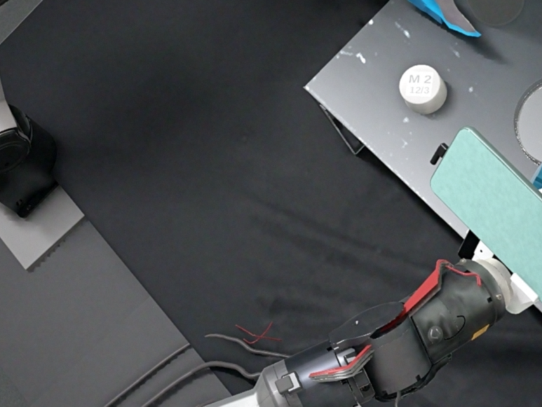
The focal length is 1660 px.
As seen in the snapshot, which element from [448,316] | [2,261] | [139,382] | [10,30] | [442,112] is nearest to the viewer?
[448,316]

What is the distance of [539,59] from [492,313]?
0.335m

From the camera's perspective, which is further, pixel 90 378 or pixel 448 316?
pixel 90 378

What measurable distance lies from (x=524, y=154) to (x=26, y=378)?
0.637 meters

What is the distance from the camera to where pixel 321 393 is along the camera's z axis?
1278mm

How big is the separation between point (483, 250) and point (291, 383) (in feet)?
0.664

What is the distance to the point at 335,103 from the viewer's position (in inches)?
63.37

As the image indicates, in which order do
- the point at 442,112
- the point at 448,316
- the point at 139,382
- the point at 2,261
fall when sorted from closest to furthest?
1. the point at 448,316
2. the point at 442,112
3. the point at 139,382
4. the point at 2,261

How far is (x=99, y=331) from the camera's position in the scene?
1.831 meters

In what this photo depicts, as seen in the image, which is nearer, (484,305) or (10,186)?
(484,305)

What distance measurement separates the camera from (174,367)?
1.753m

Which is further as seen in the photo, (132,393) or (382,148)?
(132,393)

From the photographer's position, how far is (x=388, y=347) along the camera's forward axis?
1.274 m

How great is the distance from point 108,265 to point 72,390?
15.2 centimetres

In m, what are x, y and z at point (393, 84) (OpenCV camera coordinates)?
(0.118, -0.114, 1.597)

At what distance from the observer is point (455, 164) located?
1.333m

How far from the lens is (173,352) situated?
175.3cm

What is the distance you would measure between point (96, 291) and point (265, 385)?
59.0 centimetres

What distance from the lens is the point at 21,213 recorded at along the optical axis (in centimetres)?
187.9

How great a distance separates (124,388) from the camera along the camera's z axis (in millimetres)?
1764

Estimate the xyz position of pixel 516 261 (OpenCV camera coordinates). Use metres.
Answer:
(0.195, 0.046, 1.316)

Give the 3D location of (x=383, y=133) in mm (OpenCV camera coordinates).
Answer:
(107, -66, 1585)

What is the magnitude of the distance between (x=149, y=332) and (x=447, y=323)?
0.548 m
